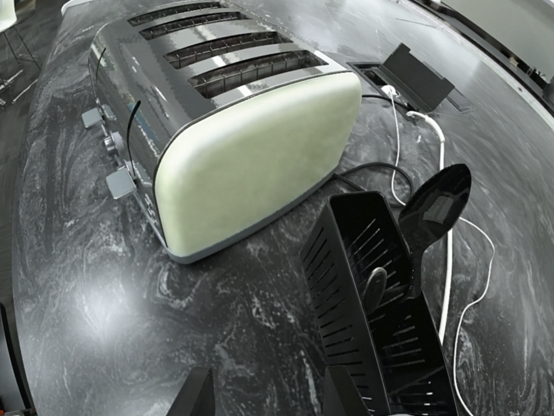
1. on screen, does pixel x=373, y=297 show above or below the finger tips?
Above
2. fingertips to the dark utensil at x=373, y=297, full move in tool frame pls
Right by 0.072 m; up by 0.001 m; forward by 0.101 m
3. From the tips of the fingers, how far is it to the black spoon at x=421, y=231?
0.183 m
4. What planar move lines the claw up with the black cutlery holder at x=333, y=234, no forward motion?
Right by 0.051 m; up by 0.044 m
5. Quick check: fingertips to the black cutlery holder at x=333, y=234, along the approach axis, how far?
0.141 m
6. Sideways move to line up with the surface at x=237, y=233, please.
Left by 0.035 m
